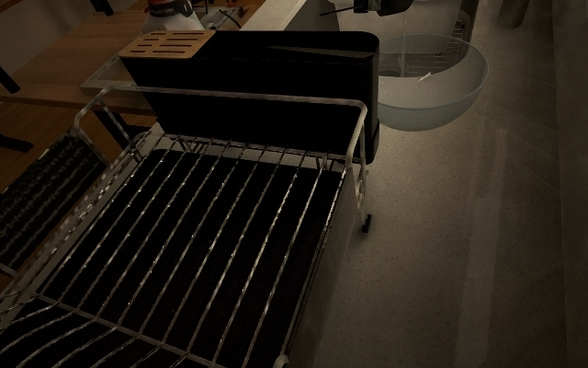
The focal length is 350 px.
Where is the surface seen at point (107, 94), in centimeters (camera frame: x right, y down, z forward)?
(-58.0, -27.8, 107.2)

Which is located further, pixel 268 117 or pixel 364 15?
pixel 364 15

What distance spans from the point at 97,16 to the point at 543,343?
6.288ft

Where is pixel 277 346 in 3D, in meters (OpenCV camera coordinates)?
(-0.015, 0.141, 0.300)

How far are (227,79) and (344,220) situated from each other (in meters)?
0.205

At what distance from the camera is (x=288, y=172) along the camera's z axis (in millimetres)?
422

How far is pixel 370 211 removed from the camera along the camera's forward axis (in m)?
0.432

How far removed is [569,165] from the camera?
1.300ft

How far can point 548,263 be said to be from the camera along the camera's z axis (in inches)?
13.91

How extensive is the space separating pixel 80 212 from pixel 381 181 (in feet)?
1.473

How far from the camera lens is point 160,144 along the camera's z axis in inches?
23.43

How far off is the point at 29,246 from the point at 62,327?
9.1cm

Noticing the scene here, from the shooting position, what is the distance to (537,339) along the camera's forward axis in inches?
12.33

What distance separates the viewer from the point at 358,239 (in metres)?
0.410

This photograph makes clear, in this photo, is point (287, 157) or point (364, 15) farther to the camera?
point (364, 15)

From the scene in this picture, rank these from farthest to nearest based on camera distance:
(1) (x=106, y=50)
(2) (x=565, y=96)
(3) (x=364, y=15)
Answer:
(1) (x=106, y=50) → (3) (x=364, y=15) → (2) (x=565, y=96)

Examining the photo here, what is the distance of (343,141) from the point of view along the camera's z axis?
0.380 m
